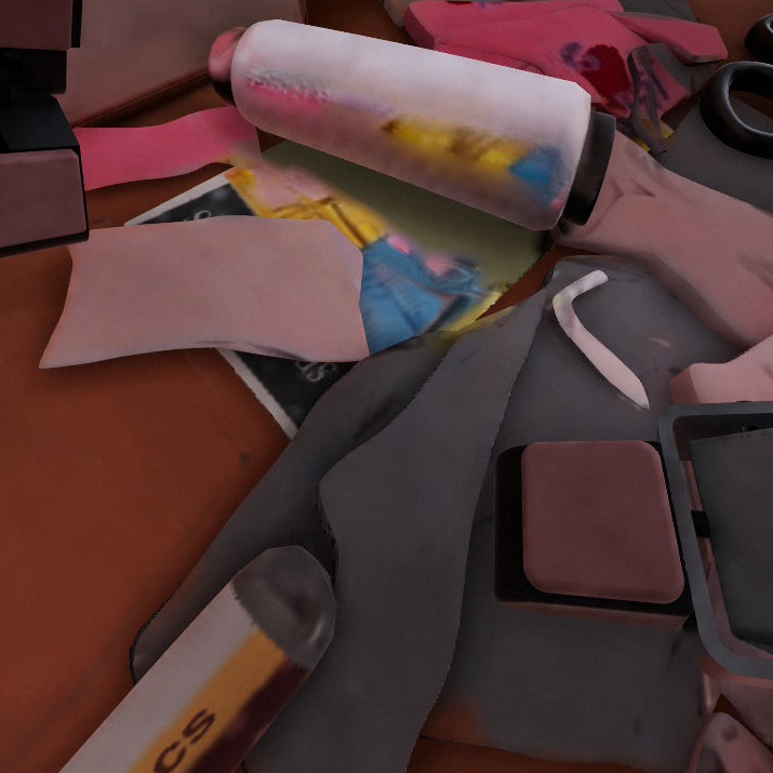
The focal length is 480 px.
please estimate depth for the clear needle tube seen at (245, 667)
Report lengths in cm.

8.5 centimeters.

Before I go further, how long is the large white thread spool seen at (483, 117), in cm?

11.6 centimeters.

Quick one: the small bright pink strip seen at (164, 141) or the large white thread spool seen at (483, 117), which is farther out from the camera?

The small bright pink strip.

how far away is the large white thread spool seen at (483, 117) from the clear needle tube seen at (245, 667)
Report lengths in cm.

12.9 centimeters.

